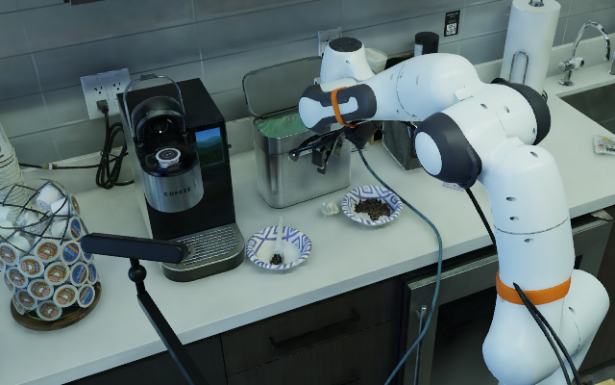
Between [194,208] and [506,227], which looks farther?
[194,208]

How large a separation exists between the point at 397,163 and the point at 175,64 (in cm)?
65.9

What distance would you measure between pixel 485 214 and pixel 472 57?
642 millimetres

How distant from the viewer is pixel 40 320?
1.489 meters

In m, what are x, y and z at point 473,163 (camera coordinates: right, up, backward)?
(0.237, 0.042, -1.007)

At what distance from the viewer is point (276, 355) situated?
65.38 inches

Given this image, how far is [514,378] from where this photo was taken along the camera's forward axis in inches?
40.82

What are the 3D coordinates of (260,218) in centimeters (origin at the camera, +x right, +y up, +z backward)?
(-11.8, -6.7, -178.0)

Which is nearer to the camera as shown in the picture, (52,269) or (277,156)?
(52,269)

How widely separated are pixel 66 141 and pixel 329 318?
2.657 feet

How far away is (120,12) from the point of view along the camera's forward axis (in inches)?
66.39

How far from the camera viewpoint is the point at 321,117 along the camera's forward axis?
134.5cm

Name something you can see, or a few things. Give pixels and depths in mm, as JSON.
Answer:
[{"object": "coffee pod", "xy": [70, 251], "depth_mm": 1418}]

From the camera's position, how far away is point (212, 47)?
1832mm

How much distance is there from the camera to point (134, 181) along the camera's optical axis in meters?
1.833

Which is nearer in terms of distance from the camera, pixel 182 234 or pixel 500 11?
pixel 182 234

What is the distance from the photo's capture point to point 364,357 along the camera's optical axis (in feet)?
5.917

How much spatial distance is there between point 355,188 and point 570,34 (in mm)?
994
